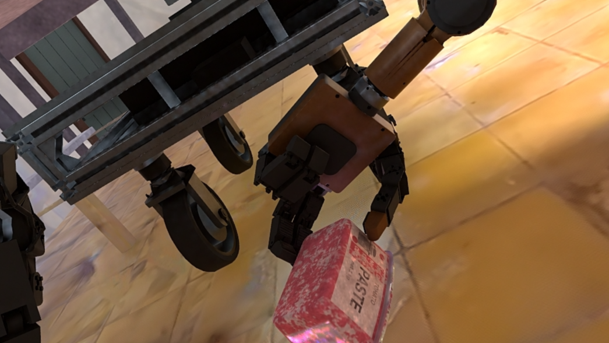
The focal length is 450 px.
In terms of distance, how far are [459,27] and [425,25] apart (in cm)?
3.8

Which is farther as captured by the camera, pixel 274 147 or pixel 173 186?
pixel 173 186

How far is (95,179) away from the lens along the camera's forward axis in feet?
2.165

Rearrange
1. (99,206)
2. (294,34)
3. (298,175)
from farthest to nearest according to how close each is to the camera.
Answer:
(99,206)
(294,34)
(298,175)

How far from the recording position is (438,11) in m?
0.500

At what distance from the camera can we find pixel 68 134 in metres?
2.102

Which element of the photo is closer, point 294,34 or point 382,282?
point 382,282

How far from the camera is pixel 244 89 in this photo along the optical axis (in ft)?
2.005

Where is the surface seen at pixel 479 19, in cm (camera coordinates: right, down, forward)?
(19.5, -16.9, 49.8)

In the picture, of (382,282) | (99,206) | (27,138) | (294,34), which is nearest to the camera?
(382,282)

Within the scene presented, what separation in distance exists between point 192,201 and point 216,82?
29.2 cm

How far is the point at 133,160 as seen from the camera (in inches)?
25.55

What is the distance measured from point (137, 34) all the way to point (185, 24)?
1566mm

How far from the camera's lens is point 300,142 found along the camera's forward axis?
54.9 centimetres

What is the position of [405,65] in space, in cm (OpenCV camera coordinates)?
(11.6, -12.2, 51.7)

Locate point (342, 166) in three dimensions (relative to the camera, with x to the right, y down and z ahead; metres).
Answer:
(0.051, -0.006, 0.599)

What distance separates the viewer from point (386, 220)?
543mm

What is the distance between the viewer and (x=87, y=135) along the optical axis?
2070mm

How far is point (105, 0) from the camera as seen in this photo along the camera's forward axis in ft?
6.269

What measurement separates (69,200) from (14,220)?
1.050 ft

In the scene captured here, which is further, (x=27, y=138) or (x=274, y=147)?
(x=27, y=138)

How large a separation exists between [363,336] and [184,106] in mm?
379

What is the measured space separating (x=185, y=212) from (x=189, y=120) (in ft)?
0.579
